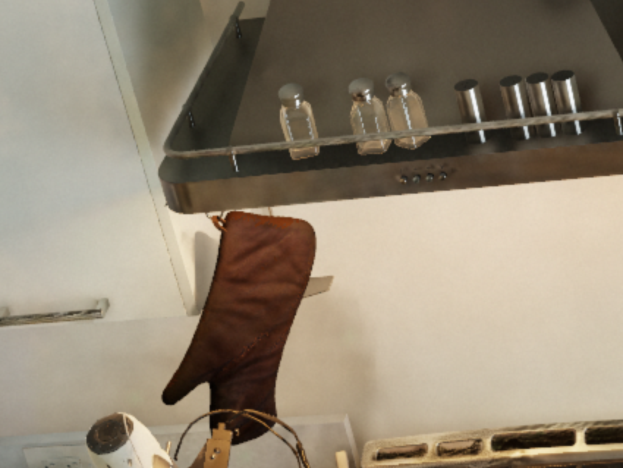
Work out how far the glass shaker near (292,101) is from the camera's viewpoint. Answer: 3.97 m
From the camera's viewpoint, is the metal shaker near (566,100) closer in than the point at (354,414)? Answer: Yes
From where this photo was taken, how far away is the brown oven mitt near (268,295)? Answer: 4.30 m
Measure the metal shaker near (566,100) to the glass shaker near (292,101), straight line. Answer: 0.37 m
Distance of the point at (603,395) from the lens? Answer: 4.65 m
Estimate the camera's range to the point at (595,217). Answer: 4.48 m
How much distance separates the camera from the point at (144,244)? Answer: 4.30 m
